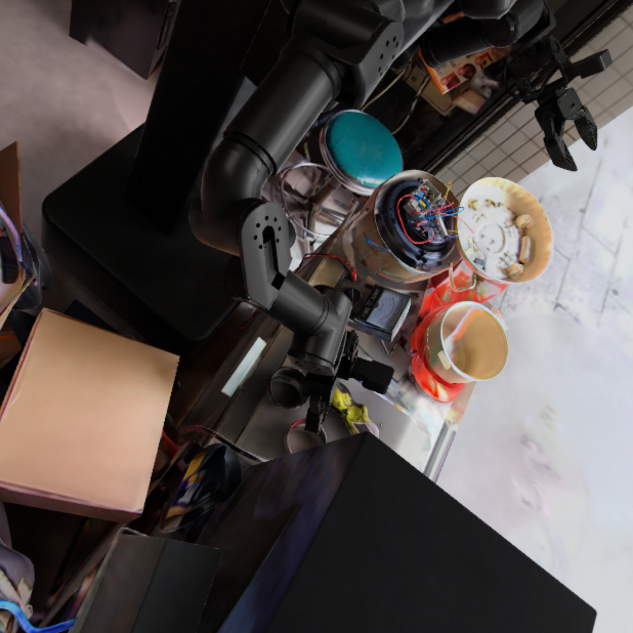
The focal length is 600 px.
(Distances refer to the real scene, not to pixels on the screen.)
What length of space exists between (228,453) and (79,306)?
2.401 ft

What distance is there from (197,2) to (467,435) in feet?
6.84

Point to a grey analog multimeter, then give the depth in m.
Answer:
(368, 303), 1.331 m

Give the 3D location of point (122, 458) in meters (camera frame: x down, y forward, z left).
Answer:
(0.248, 1.047, 0.339)

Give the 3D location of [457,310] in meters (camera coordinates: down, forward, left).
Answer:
(-0.014, 1.450, -0.341)

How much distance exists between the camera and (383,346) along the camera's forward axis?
1.36m

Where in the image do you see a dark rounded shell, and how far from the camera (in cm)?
(198, 489), 104.5 cm

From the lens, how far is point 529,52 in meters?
1.17

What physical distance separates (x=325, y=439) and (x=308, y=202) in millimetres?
1329

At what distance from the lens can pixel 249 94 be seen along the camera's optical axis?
52.80 inches

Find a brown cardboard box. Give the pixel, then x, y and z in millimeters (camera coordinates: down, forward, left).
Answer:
(71, 444), at (215, 1008, 413)

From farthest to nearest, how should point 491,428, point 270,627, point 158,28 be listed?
point 491,428
point 158,28
point 270,627

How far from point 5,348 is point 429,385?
893 millimetres

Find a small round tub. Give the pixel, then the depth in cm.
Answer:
(284, 380), 127.7 cm

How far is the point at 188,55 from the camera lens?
1237 mm

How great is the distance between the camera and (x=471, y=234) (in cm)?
141.7

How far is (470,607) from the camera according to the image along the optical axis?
72.1 centimetres

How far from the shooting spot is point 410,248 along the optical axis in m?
1.33

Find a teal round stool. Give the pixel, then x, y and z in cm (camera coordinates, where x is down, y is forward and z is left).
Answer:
[356,151], at (-55.8, 202.9, -13.7)

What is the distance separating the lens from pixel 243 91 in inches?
50.27

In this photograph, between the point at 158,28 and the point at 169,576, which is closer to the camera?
the point at 169,576

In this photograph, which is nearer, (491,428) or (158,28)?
(158,28)
